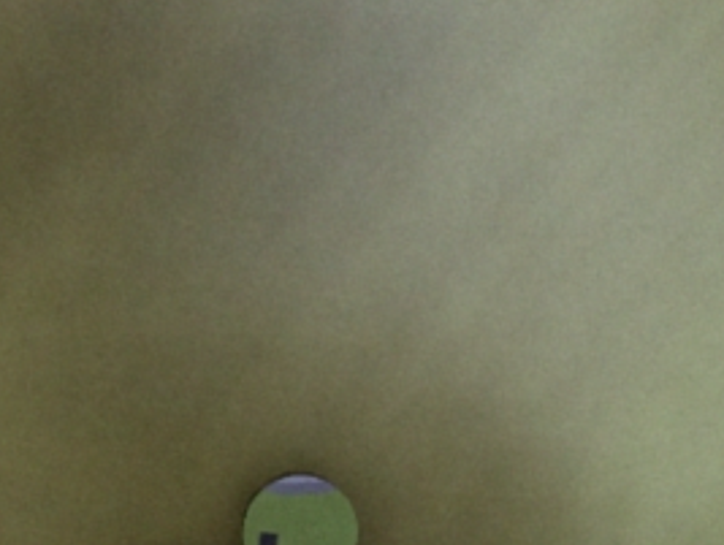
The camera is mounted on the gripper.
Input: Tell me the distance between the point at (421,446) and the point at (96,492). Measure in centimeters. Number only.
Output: 4.1
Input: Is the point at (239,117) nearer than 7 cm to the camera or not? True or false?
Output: false
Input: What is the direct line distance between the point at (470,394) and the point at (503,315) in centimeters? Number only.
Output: 1.0
